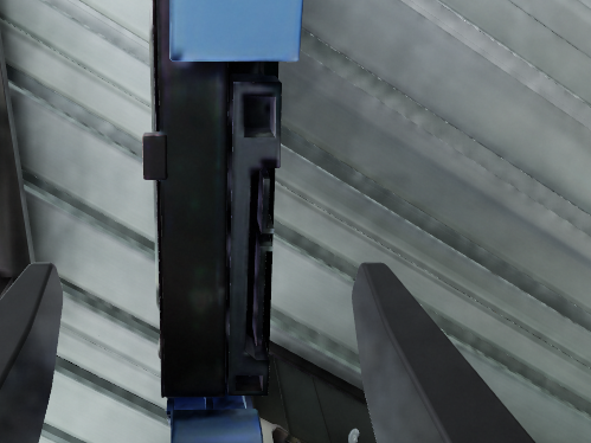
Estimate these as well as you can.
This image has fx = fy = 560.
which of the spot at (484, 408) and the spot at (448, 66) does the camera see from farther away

The spot at (448, 66) is further away.

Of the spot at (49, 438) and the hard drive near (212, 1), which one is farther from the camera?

The spot at (49, 438) is deeper.

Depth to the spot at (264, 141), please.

Somewhere near 9.6 cm.

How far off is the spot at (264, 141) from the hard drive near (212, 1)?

My estimate is 2.6 cm.

